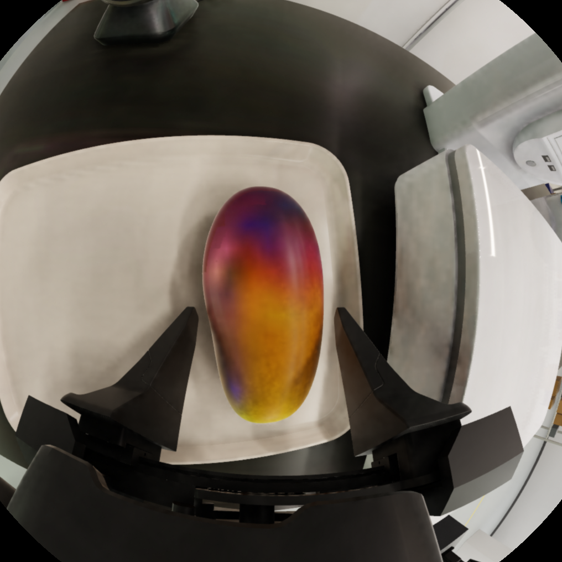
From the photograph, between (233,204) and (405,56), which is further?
(405,56)

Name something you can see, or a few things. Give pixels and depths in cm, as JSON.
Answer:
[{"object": "mango", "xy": [269, 259], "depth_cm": 10.6}]

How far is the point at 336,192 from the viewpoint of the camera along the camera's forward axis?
0.580 ft

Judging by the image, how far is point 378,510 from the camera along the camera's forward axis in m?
0.01

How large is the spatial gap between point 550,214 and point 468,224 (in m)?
0.41

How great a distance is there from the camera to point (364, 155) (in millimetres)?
195

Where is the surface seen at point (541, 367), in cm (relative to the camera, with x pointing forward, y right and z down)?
(14.9, 28.9, 9.6)

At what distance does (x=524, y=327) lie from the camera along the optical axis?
125 millimetres

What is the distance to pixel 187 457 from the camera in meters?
0.14

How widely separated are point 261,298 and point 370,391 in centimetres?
5.9

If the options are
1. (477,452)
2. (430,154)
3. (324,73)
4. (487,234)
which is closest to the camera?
(477,452)

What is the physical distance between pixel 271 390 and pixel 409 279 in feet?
0.39

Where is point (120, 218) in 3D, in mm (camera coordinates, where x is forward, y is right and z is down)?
(139, -109, -42)

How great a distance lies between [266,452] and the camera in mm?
150

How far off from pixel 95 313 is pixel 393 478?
0.19m

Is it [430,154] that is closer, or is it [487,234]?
[487,234]

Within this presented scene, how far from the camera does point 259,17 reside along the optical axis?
6.86 inches

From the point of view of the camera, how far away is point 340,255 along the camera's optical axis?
17.8cm
